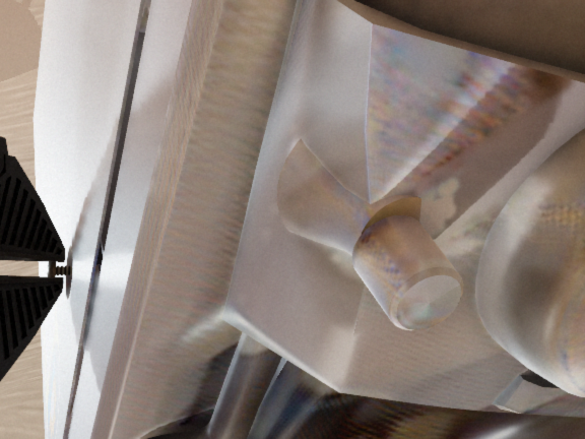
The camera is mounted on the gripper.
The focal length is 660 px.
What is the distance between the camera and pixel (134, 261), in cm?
Somewhere near 12.7 centimeters.
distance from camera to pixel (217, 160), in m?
Around 0.114 meters.
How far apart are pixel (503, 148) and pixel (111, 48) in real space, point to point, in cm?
9.9 centimeters
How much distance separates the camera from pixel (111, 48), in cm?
Pixel (111, 48) sits about 15.6 centimeters away.
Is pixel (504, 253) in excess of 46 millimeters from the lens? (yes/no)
Yes.
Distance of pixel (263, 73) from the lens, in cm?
10.7 centimeters.
